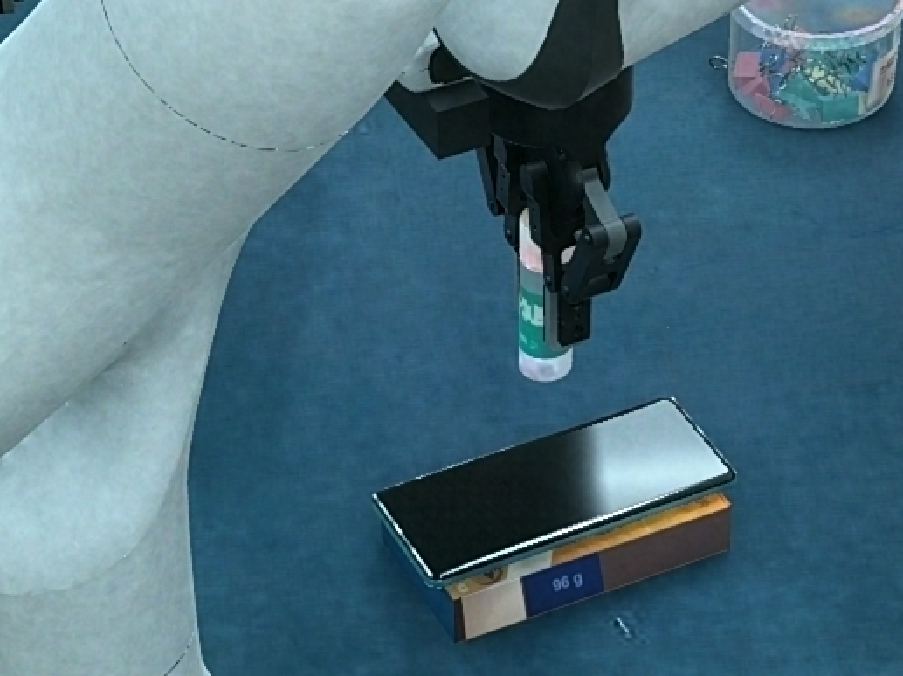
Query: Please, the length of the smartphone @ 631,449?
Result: 0.17 meters.
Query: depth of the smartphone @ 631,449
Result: 1.75 meters.
